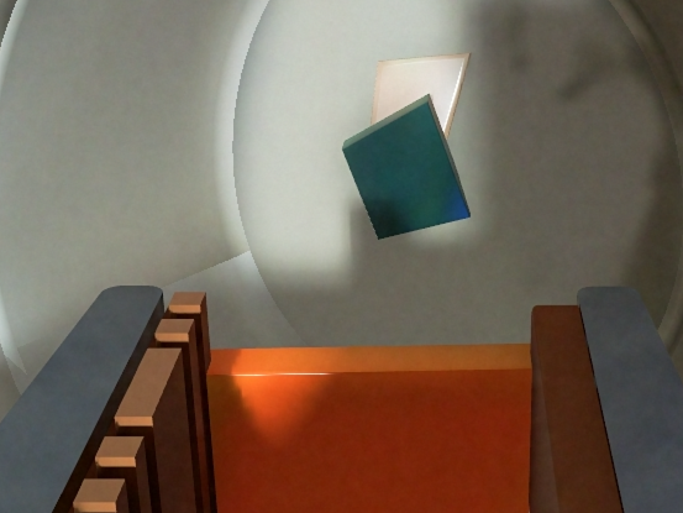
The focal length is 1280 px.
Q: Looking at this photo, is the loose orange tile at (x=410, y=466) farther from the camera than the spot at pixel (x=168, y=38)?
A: Nope.
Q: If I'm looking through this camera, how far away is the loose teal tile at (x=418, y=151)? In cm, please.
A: Around 16.8 cm.
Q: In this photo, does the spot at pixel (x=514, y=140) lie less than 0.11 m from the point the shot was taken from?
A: Nope.
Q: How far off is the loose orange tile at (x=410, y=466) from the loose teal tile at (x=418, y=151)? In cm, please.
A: Roughly 8.7 cm.
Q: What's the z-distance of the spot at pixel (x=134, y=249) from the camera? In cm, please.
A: Maybe 14.6 cm.
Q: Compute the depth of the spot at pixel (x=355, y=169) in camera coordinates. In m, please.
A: The spot at pixel (x=355, y=169) sits about 0.170 m away.
